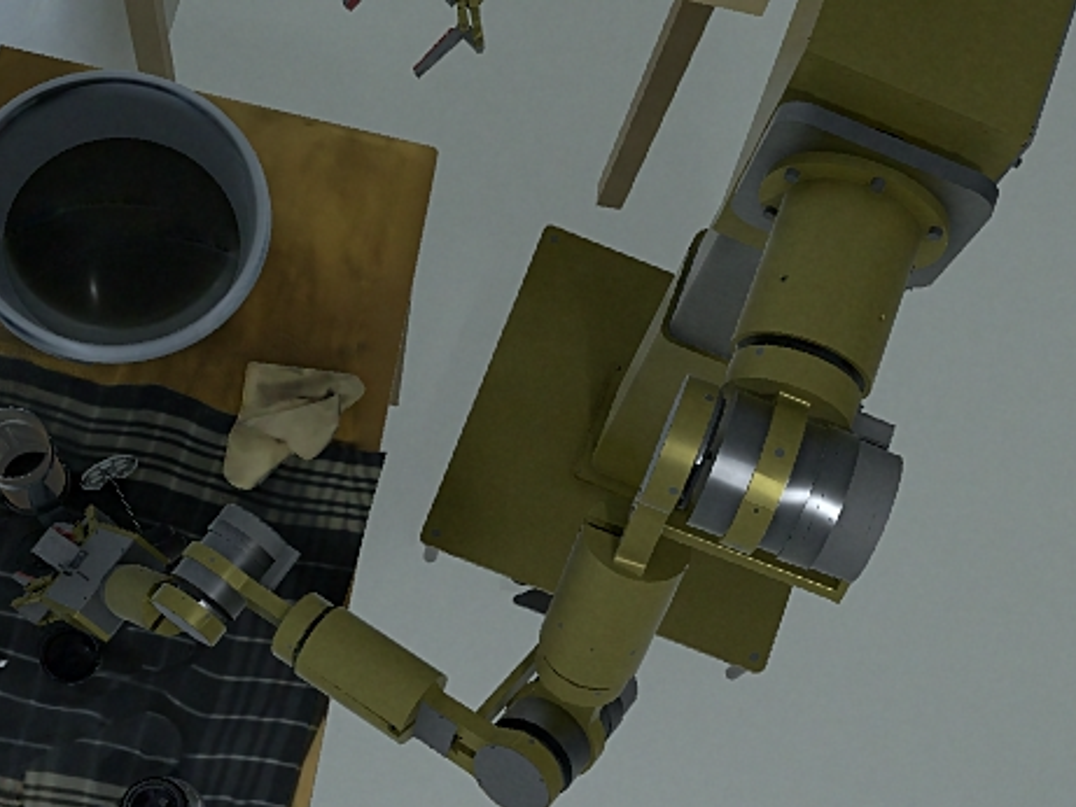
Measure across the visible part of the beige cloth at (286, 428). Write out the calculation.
True span ≈ 10.3 cm
Edges: (238, 416), (330, 440)
Span in pixels = √((330 − 238)² + (440 − 416)²) = 95 px
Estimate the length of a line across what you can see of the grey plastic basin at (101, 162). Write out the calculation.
True span ≈ 31.5 cm
Edges: (75, 72), (146, 358)
Span in pixels = √((146 − 75)² + (358 − 72)²) = 295 px
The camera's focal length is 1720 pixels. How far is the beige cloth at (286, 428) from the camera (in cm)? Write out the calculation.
Distance = focal length × true span ÷ span in pixels = 1720 × 10.3 ÷ 95 = 186.5 cm
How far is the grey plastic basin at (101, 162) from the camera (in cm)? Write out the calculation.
Distance = focal length × true span ÷ span in pixels = 1720 × 31.5 ÷ 295 = 183.7 cm
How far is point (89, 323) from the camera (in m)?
1.790
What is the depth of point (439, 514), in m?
2.308
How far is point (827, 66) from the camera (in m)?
1.141
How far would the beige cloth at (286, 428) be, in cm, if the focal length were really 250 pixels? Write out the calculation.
Distance = focal length × true span ÷ span in pixels = 250 × 10.3 ÷ 95 = 27.1 cm
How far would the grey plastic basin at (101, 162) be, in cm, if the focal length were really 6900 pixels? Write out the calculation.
Distance = focal length × true span ÷ span in pixels = 6900 × 31.5 ÷ 295 = 736.8 cm
